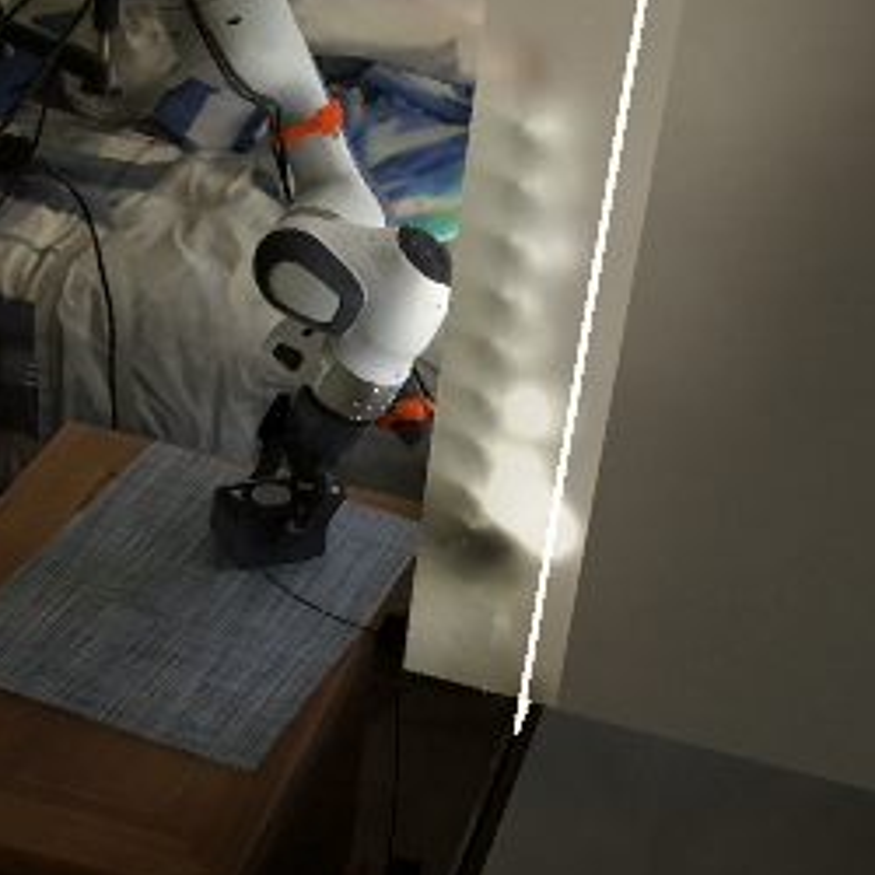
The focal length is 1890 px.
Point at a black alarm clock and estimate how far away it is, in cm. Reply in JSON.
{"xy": [246, 523], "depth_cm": 186.1}
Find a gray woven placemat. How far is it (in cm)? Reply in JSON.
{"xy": [120, 586], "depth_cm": 184.9}
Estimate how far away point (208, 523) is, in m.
1.960
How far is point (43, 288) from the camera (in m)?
2.435
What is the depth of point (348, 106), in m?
2.999
